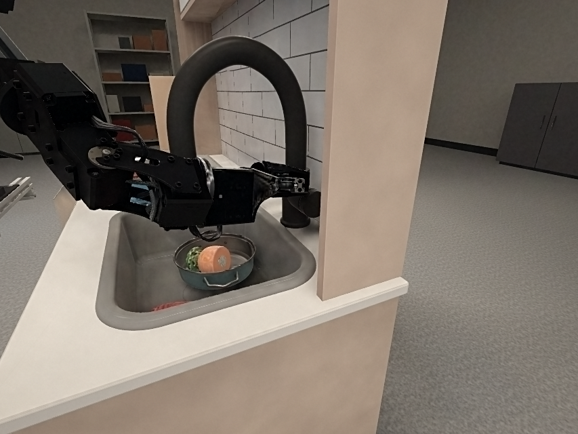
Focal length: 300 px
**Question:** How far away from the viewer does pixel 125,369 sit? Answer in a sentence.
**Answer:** I'd estimate 17 cm.

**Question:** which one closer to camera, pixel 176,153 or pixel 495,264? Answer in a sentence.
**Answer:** I'd say pixel 176,153.

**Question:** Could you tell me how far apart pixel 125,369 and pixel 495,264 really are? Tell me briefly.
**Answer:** Straight line: 183 cm.

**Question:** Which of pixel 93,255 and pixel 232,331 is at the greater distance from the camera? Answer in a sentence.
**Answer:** Pixel 93,255 is more distant.

